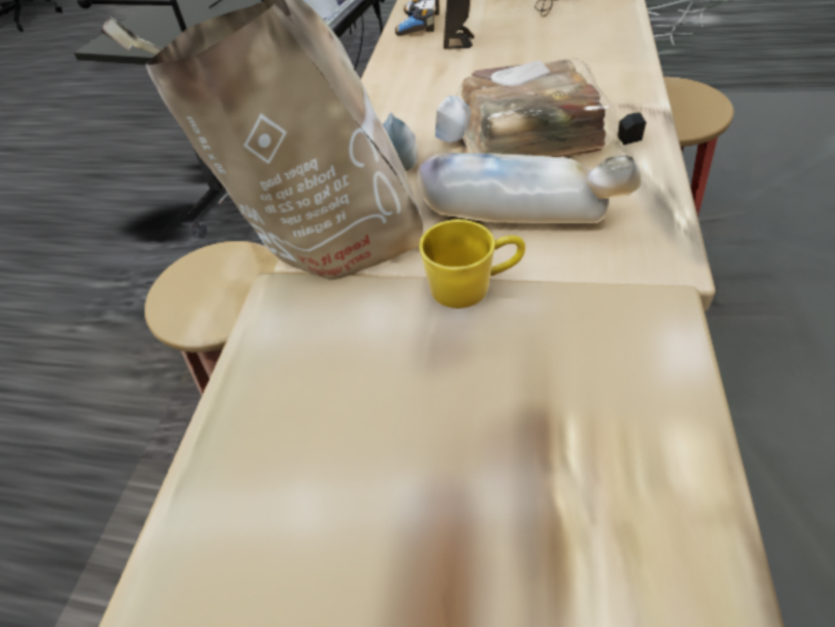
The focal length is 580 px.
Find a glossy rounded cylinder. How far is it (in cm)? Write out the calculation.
Pixel: (451, 181)
Edges: (420, 186), (635, 190)
Span in pixels = √((635 − 420)² + (190 − 186)²) = 215 px
True span ≈ 29.7 cm
Distance = focal length × true span / span in pixels = 580 × 29.7 / 215 = 80.1 cm
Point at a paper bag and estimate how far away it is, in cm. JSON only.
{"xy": [259, 72], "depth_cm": 60.2}
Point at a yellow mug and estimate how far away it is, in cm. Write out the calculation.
Pixel: (466, 272)
Edges: (430, 290), (488, 230)
Span in pixels = √((488 − 430)² + (290 − 230)²) = 83 px
True span ≈ 10.7 cm
Distance = focal length × true span / span in pixels = 580 × 10.7 / 83 = 74.8 cm
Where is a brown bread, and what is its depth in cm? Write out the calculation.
Pixel: (575, 112)
Edges: (435, 117), (612, 104)
Span in pixels = √((612 − 435)² + (117 − 104)²) = 177 px
True span ≈ 28.0 cm
Distance = focal length × true span / span in pixels = 580 × 28.0 / 177 = 91.8 cm
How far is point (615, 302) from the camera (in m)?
0.735
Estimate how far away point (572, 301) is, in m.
0.746
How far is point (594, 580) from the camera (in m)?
0.521
